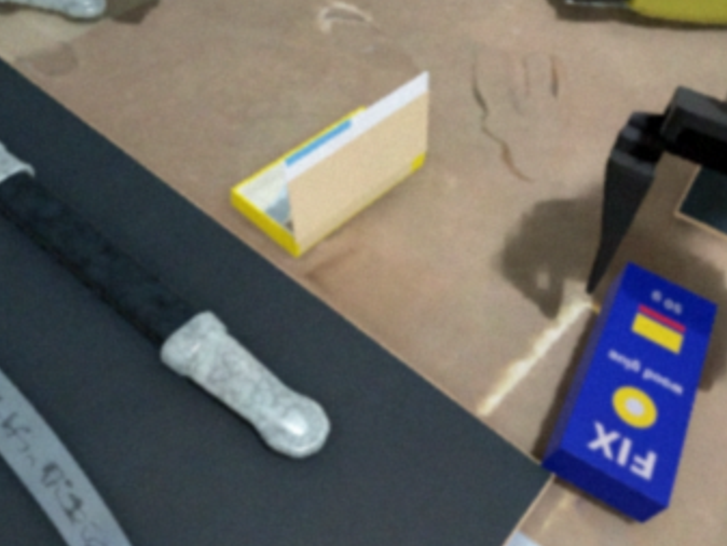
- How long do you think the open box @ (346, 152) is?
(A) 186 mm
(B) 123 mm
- B
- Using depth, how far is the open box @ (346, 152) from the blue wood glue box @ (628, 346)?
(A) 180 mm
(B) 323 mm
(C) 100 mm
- A
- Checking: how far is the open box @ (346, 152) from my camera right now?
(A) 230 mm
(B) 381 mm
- B
